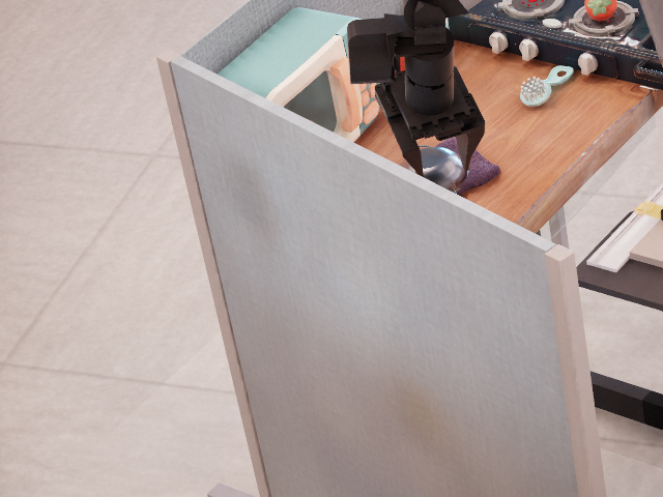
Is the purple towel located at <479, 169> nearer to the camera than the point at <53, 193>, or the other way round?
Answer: the purple towel located at <479, 169>
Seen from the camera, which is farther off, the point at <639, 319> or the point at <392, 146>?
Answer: the point at <639, 319>
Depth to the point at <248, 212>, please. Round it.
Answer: 3.2 meters
